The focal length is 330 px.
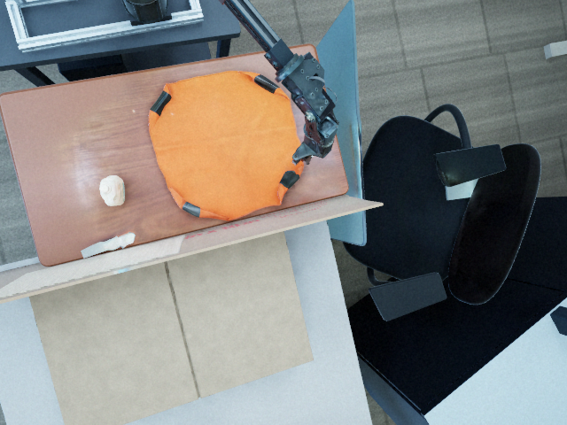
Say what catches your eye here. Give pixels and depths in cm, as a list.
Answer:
- white bottle (114, 200): 59.1 cm
- upright brown cardboard (225, 234): 60.4 cm
- orange cloth (227, 176): 69.0 cm

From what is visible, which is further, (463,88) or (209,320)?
(463,88)

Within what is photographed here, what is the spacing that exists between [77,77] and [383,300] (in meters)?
1.04

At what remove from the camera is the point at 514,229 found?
2.978ft

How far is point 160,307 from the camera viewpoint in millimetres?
641

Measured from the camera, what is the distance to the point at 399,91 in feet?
5.40

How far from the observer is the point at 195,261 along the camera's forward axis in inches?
25.86

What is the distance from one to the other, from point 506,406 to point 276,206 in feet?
2.77

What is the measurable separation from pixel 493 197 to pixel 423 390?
1.931 ft

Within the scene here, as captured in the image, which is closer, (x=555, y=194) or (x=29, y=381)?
(x=29, y=381)

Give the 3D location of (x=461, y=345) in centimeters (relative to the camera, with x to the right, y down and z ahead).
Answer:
(52.5, 39.7, 101.0)

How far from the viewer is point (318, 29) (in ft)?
5.06

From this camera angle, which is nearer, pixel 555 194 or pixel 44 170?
pixel 44 170

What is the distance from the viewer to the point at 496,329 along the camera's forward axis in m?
1.00

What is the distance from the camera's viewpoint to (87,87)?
0.63 meters

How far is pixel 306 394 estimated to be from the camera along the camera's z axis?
0.86m

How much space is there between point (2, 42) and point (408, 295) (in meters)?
1.08

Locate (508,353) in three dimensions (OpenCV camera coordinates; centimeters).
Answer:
(60.7, 38.3, 92.6)
